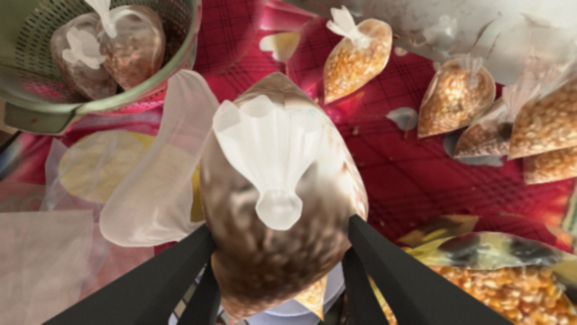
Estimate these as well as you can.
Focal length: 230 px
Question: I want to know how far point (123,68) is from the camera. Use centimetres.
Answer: 27.8 centimetres

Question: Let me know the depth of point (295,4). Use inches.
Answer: 25.5 inches

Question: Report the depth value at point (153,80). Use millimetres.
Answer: 245 millimetres

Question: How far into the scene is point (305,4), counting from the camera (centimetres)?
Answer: 62.5 centimetres

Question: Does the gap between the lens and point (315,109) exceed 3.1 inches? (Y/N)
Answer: Y

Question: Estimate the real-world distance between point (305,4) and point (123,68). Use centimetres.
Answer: 53.0 centimetres

